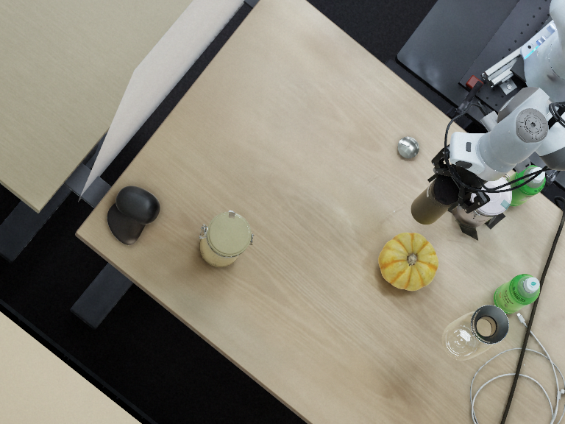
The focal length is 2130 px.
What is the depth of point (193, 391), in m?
5.311
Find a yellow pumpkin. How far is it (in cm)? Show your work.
Pixel: (410, 267)
Endpoints: (387, 241), (429, 283)
Span in the image = sqrt((429 - 387)^2 + (283 - 241)^2) = 59 px
True span: about 12.7 cm
Distance = focal length * true span / span in the image = 2130 * 12.7 / 59 = 458.5 cm
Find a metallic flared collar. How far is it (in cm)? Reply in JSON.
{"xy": [497, 314], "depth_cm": 441.0}
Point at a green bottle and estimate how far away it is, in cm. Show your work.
Pixel: (513, 295)
Endpoints: (509, 281), (523, 306)
Span in the image = sqrt((523 - 509)^2 + (306 - 281)^2) = 29 px
True span: about 6.3 cm
Distance = focal length * true span / span in the image = 2130 * 6.3 / 29 = 462.7 cm
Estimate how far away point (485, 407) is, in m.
4.616
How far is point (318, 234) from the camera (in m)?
4.610
